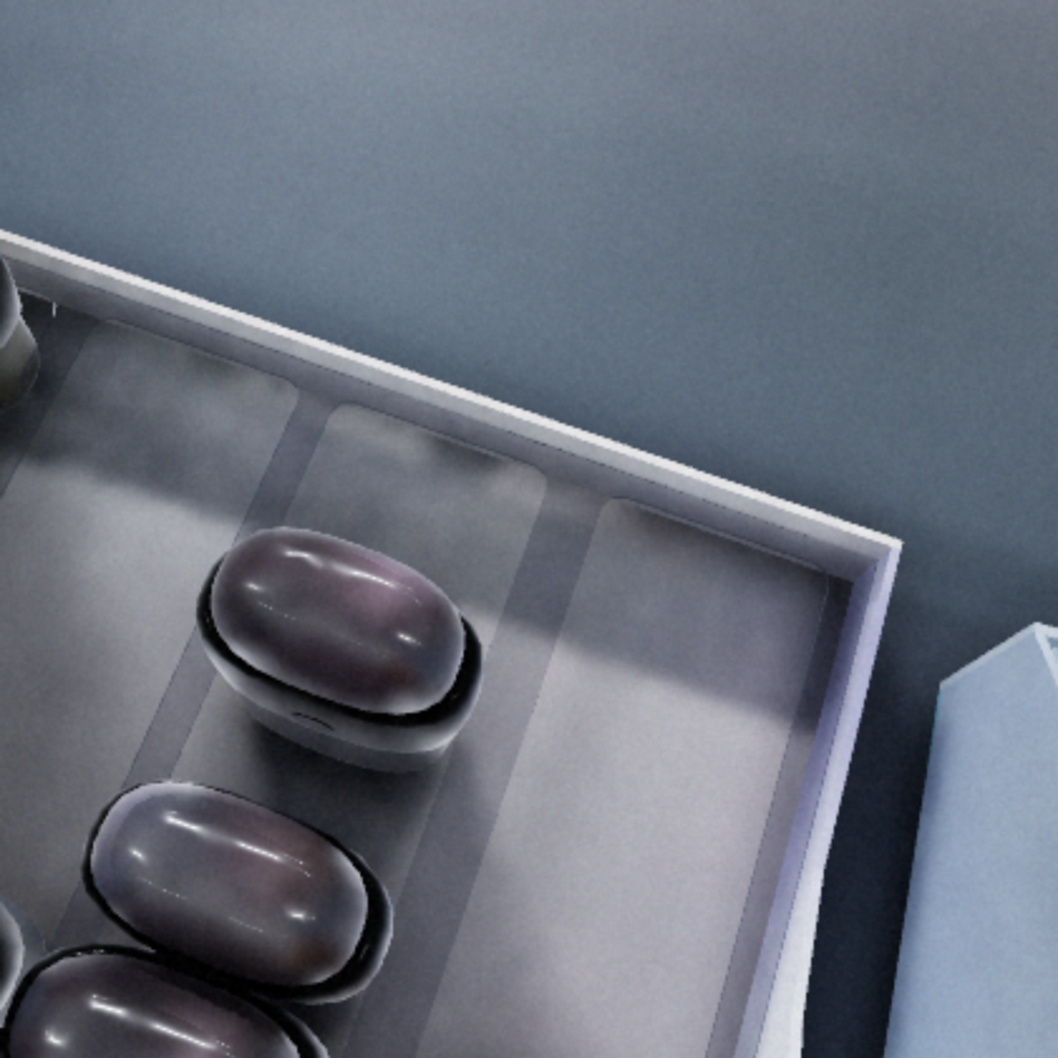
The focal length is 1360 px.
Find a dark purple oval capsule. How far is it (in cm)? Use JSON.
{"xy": [248, 880], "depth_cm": 14.2}
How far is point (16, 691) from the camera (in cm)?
20.6
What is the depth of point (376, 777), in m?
0.20
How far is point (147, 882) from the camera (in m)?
0.14
